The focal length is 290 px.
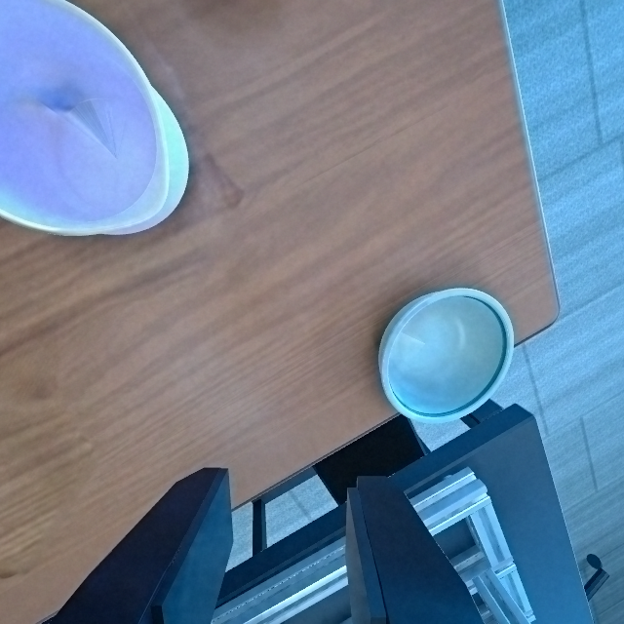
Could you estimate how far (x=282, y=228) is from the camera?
0.136m

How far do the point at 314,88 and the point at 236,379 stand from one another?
0.138 m

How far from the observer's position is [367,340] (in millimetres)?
160

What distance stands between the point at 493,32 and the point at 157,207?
0.538 ft

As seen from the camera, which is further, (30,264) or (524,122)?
(524,122)

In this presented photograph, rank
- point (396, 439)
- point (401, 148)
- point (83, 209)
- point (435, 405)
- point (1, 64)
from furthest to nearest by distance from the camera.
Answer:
point (396, 439)
point (435, 405)
point (401, 148)
point (83, 209)
point (1, 64)

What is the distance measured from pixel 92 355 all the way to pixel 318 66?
0.160m

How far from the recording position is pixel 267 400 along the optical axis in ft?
0.519

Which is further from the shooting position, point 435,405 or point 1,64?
point 435,405

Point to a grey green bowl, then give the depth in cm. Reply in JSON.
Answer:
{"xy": [455, 370], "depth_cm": 16.9}

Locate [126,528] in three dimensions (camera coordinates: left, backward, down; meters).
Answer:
(0.103, -0.163, 0.120)

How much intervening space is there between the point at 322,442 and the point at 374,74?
0.608 feet

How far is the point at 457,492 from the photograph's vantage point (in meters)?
0.227

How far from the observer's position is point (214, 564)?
68 millimetres

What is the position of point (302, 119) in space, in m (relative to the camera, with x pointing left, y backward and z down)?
(0.004, -0.126, -0.083)

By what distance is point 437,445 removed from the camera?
1128 millimetres

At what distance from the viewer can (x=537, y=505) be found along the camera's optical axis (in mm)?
277

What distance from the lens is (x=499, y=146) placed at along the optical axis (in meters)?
0.145
